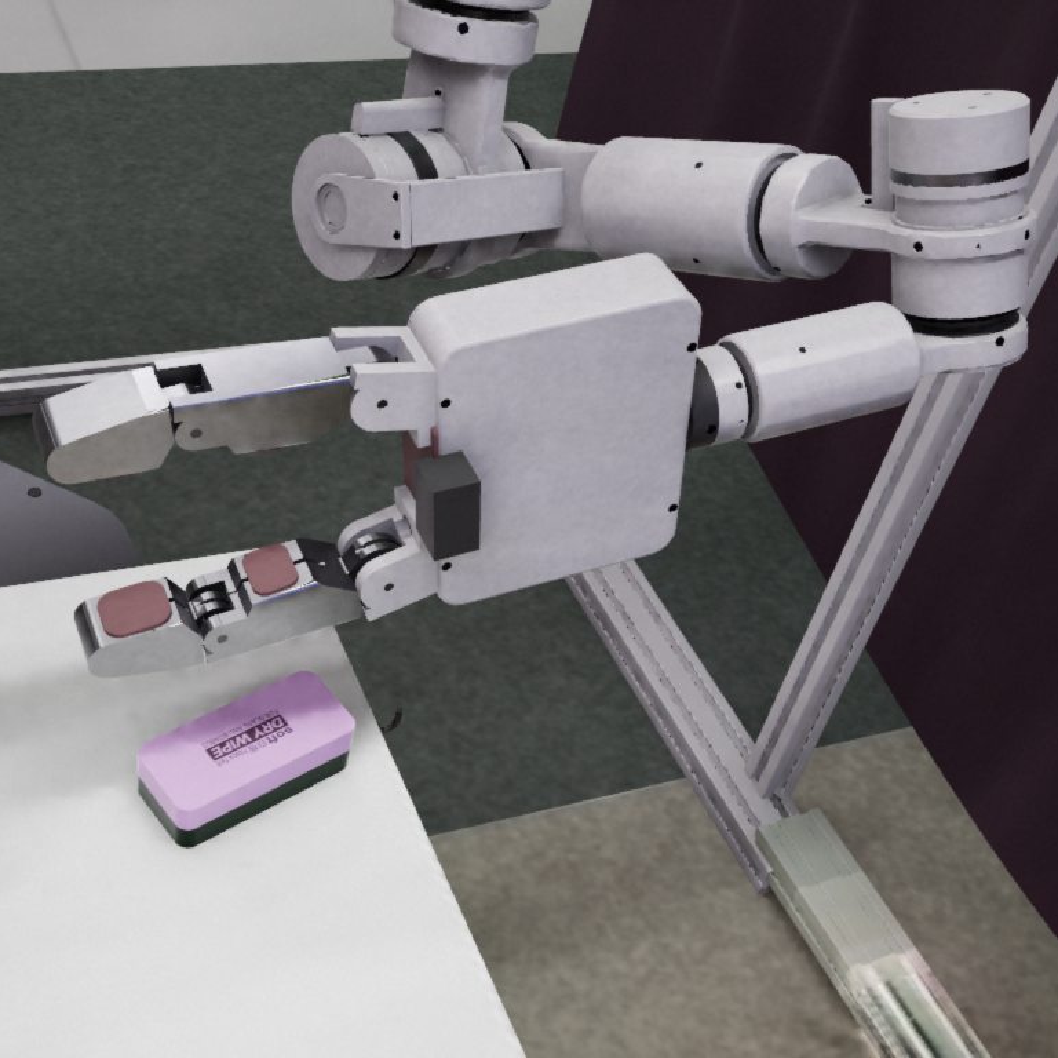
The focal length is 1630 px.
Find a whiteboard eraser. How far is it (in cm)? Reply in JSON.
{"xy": [178, 787], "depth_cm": 80.0}
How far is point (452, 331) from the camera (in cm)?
69.6
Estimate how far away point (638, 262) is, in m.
0.737
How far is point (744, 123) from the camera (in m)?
2.083
